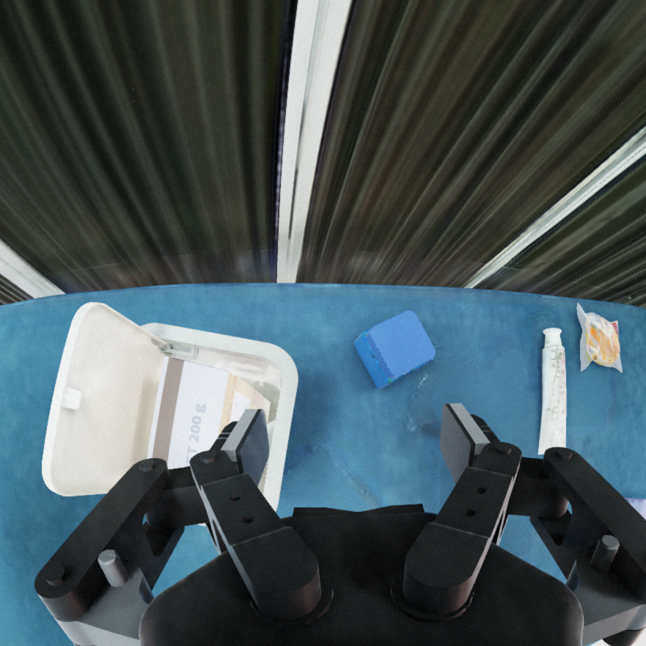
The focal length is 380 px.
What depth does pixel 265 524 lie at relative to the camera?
68mm

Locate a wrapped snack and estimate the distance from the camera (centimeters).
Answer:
(604, 342), 48.8 centimeters

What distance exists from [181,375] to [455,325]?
373 mm

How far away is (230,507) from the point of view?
0.07 metres

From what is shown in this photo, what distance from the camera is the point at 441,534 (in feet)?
0.19

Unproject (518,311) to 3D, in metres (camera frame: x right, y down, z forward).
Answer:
(0.285, -0.024, 0.511)

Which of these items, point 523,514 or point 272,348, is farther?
point 272,348

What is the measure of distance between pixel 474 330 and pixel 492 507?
45.7cm

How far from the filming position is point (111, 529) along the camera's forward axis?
71mm

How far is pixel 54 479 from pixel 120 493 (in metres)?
0.13

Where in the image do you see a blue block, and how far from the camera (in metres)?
[396,334], 0.407 metres

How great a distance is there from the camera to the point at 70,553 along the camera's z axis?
6.0cm

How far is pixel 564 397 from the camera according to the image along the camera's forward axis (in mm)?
461

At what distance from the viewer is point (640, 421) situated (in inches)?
19.27

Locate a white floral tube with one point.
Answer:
(548, 418)

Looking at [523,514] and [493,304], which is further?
[493,304]

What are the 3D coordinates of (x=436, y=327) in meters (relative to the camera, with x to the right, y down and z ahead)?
(0.147, 0.004, 0.484)

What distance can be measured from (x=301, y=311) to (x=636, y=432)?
593 millimetres

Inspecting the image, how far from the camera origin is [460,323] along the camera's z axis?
490 mm

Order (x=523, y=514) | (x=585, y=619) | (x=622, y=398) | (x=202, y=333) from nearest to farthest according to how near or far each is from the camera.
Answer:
(x=585, y=619) → (x=523, y=514) → (x=202, y=333) → (x=622, y=398)
